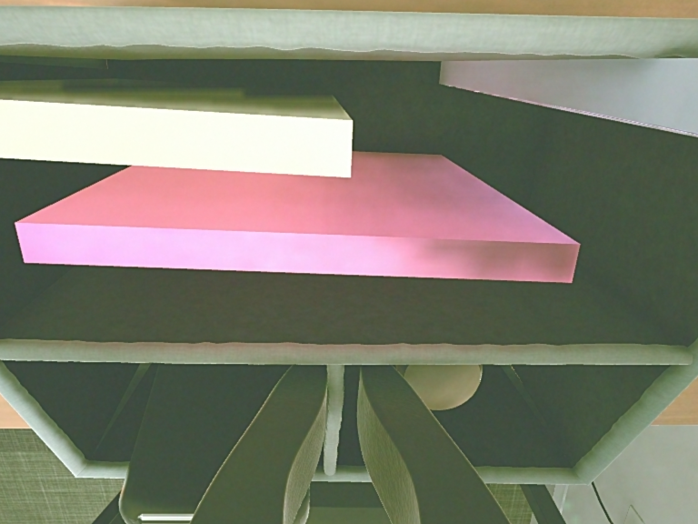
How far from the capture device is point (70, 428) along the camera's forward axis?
14.6 cm

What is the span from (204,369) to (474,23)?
145 millimetres

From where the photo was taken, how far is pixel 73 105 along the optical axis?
0.06 m

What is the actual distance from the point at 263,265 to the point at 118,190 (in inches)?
1.88

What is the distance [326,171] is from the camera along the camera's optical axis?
6.9cm

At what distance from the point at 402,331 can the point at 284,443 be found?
0.132ft

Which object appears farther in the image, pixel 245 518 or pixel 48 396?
pixel 48 396

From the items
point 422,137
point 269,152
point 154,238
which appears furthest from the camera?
point 422,137

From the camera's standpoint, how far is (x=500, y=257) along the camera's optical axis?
0.307ft

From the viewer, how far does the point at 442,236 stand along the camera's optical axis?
9.3 cm

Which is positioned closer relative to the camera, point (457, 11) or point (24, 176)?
point (24, 176)

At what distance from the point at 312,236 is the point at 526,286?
8.5cm

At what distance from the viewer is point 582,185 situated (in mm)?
166

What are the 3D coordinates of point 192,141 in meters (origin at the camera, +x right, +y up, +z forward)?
(-0.022, 0.017, 0.066)

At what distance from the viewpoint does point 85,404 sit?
0.511 ft

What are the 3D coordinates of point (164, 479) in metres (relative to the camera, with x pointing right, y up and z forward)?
(-0.056, -0.066, 0.141)

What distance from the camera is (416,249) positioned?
92 mm
